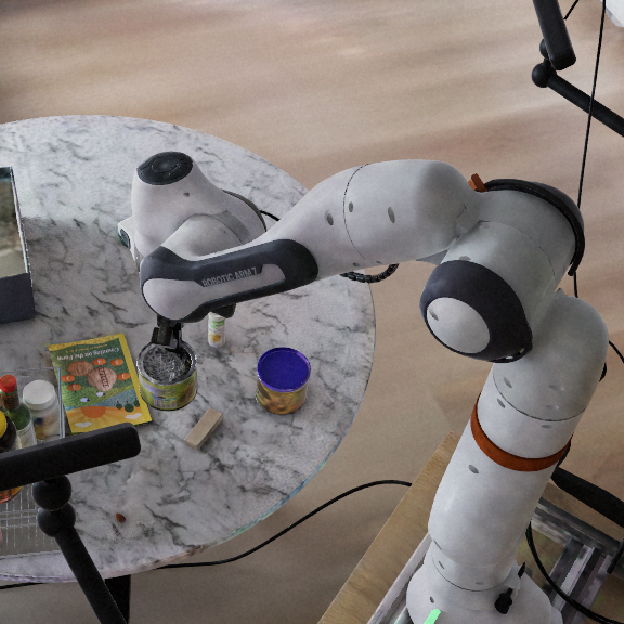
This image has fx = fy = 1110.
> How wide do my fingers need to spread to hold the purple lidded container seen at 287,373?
About 0.1 meters.
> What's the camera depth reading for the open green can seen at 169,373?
About 1.6 meters.
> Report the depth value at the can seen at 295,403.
About 1.8 meters.
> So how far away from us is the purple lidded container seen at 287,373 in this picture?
About 1.8 meters.
